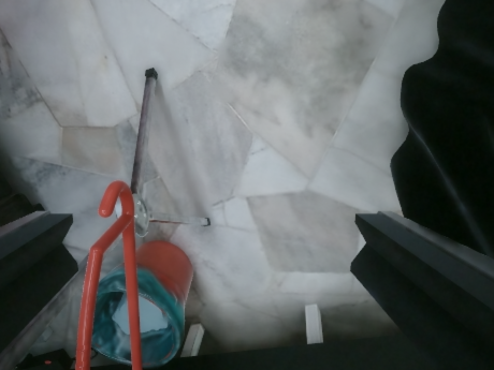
What's the camera depth reading for the empty red hanger near [113, 233]?
20 centimeters.
Is the empty red hanger near [113, 233] left or right of the robot hand?
Left.
Is the surface at [493, 182] on the gripper's right or left side?
Right.
how much further forward from the fingertips to the surface at [493, 182]
29 centimeters.
